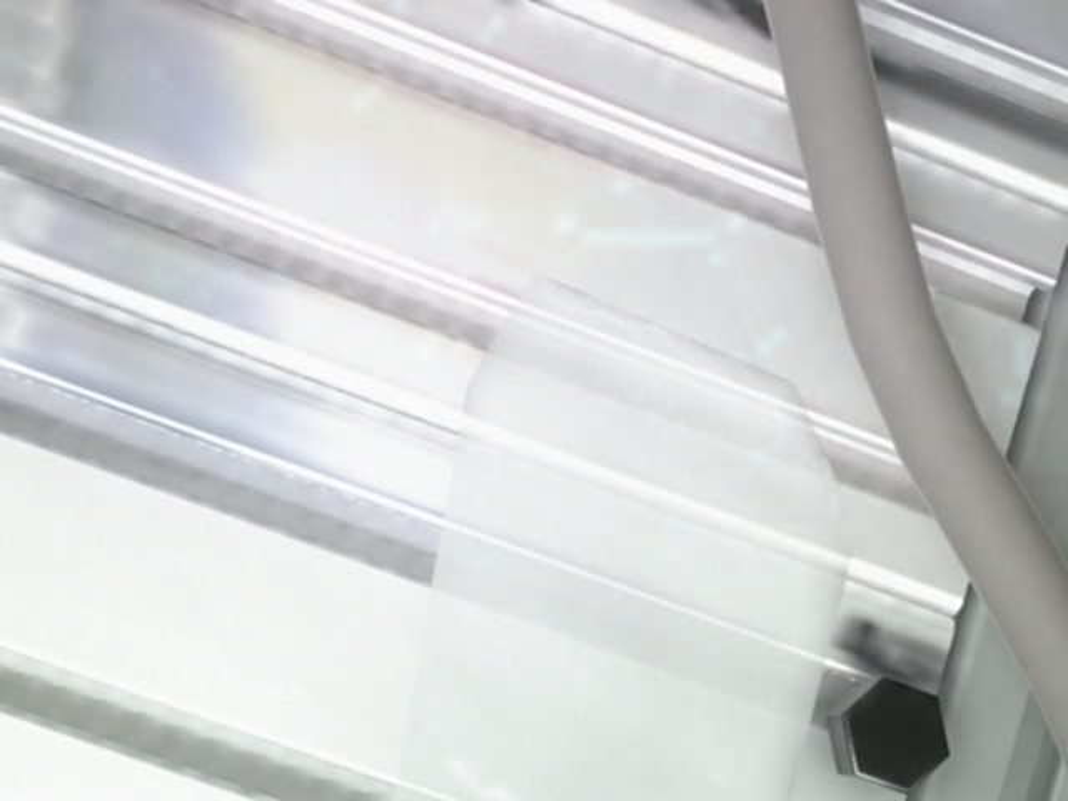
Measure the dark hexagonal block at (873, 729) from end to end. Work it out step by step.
True size ≈ 2.1 cm
Endpoints: (827, 713), (949, 757)
Size in the image = √((949 − 827)² + (757 − 713)²) = 130 px
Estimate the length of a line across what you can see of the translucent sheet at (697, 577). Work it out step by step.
True size ≈ 6.8 cm
Endpoints: (440, 532), (840, 603)
Size in the image = √((840 − 440)² + (603 − 532)²) = 406 px
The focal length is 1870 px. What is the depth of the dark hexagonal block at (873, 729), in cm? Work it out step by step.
Distance from the camera = focal length × true size ÷ size in the image = 1870 × 2.1 ÷ 130 = 30.2 cm
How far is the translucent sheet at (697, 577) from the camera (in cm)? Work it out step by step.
Distance from the camera = focal length × true size ÷ size in the image = 1870 × 6.8 ÷ 406 = 31.3 cm
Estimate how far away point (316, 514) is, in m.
0.324
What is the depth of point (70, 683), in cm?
31.3
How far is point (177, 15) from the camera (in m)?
0.323
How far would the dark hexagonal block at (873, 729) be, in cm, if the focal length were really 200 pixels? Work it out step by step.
Distance from the camera = focal length × true size ÷ size in the image = 200 × 2.1 ÷ 130 = 3.2 cm
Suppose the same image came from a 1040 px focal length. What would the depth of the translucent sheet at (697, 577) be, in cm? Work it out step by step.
Distance from the camera = focal length × true size ÷ size in the image = 1040 × 6.8 ÷ 406 = 17.4 cm
